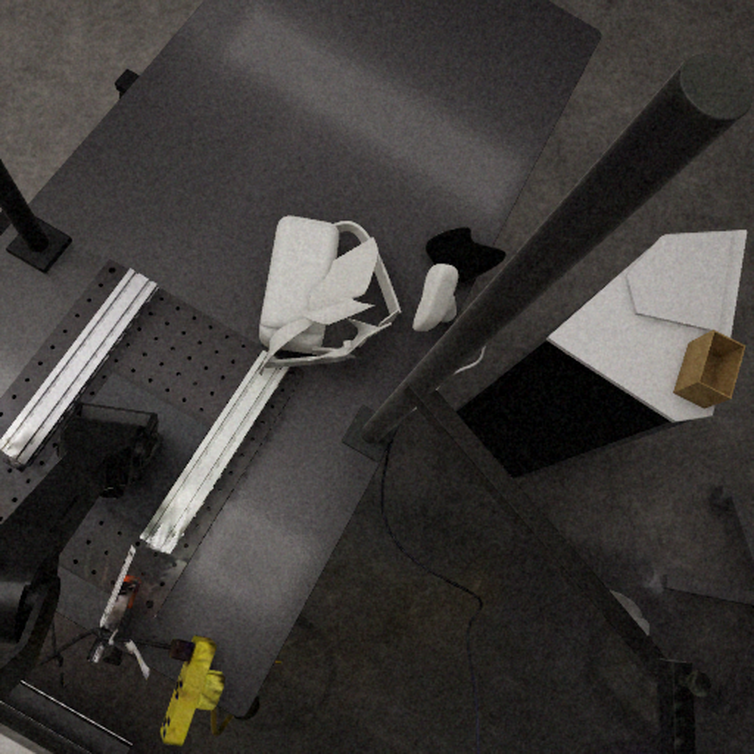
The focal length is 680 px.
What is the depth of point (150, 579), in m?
0.799
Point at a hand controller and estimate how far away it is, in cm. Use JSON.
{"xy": [442, 284], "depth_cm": 84.7}
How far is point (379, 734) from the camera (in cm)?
157.3
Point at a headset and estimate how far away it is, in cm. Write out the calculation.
Pixel: (305, 265)
Opposite edges: (265, 296), (396, 296)
Size in the image = 396 − 265 = 131 px
True size ≈ 18.3 cm
Depth = focal length × true size ÷ size in the image = 680 × 18.3 ÷ 131 = 95.0 cm
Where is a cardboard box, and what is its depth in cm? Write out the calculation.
Pixel: (706, 377)
Opposite edges: (698, 406), (721, 333)
Size in the image = √((721 − 698)² + (406 − 333)²) = 77 px
True size ≈ 12.3 cm
Depth = focal length × true size ÷ size in the image = 680 × 12.3 ÷ 77 = 108.6 cm
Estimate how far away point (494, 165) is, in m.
1.064
